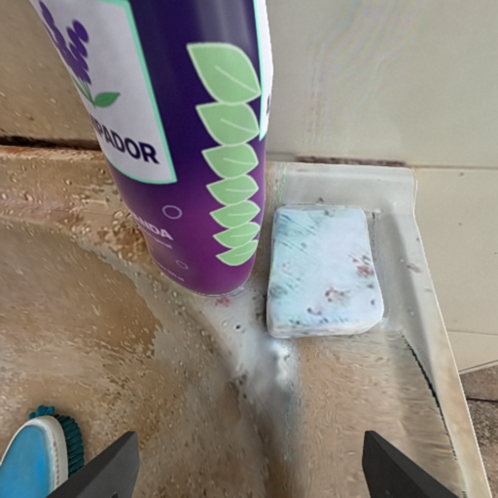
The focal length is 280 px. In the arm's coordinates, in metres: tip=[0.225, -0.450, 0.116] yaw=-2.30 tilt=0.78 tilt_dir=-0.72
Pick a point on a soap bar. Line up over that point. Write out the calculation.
Soap bar: at (305, 253)
Going straight down, the gripper lands at: (250, 440)
Offset right in the picture ≈ 0.031 m
Offset up in the picture ≈ 0.087 m
Picture right, in the arm's axes = (cos(yaw), sin(yaw)) = (cos(-2.30), sin(-2.30)) = (-0.666, -0.746)
Picture up, in the arm's axes = (-sin(yaw), cos(yaw)) = (0.746, -0.666)
Move = offset right · picture right + offset up · picture up = 0.031 · (-0.666, -0.746) + 0.087 · (0.746, -0.666) = (0.044, -0.081) m
New position = tip + move = (0.225, -0.450) + (0.044, -0.081) = (0.269, -0.531) m
Distance to move = √(0.044² + (-0.081)²) = 0.092 m
Already lined up (within 0.02 m)? 0.092 ≥ 0.02, so no
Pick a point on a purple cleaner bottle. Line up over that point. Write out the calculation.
Purple cleaner bottle: at (160, 142)
Going straight down, the gripper lands at: (250, 440)
Offset right in the picture ≈ -0.024 m
Offset up in the picture ≈ 0.071 m
Picture right, in the arm's axes = (cos(yaw), sin(yaw)) = (cos(-2.30), sin(-2.30)) = (-0.666, -0.746)
Picture up, in the arm's axes = (-sin(yaw), cos(yaw)) = (0.746, -0.666)
Move = offset right · picture right + offset up · picture up = -0.024 · (-0.666, -0.746) + 0.071 · (0.746, -0.666) = (0.069, -0.029) m
New position = tip + move = (0.225, -0.450) + (0.069, -0.029) = (0.294, -0.479) m
Distance to move = √(0.069² + (-0.029)²) = 0.075 m
Already lined up (within 0.02 m)? 0.075 ≥ 0.02, so no
